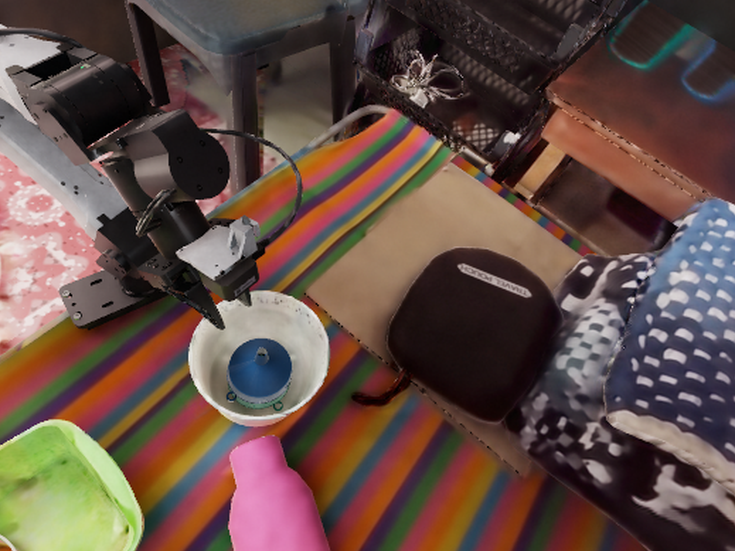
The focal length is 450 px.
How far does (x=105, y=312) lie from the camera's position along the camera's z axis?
60.9 cm

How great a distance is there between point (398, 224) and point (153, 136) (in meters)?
0.536

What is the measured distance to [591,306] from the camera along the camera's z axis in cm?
72.2

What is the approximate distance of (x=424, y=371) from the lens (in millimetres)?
669

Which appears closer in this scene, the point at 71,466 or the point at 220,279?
the point at 220,279

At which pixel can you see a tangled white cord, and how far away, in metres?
(417, 95), 1.040 metres

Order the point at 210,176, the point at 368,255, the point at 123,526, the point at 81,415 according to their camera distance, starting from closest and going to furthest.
the point at 210,176 < the point at 123,526 < the point at 81,415 < the point at 368,255

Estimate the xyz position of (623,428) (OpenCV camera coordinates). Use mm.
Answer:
(274, 163, 481)

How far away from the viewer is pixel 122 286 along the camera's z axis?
0.621 m

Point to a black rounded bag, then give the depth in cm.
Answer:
[489, 346], 65.9 cm

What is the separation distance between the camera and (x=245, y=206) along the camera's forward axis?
0.783m

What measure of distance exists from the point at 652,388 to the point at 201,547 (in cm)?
54.1

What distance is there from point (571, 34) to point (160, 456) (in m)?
0.868

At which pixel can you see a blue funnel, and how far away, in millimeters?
(249, 387), 571 millimeters

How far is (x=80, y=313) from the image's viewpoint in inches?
23.57

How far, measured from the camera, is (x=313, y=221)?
800 millimetres

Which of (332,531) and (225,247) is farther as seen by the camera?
(332,531)

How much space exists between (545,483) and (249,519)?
0.424 metres

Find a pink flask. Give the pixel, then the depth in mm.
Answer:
(271, 527), 464 mm

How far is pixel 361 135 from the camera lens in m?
0.948

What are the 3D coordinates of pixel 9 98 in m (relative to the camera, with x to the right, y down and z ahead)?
(-0.319, -0.158, 0.399)

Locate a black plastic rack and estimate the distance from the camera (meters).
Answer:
(521,31), 0.963 meters
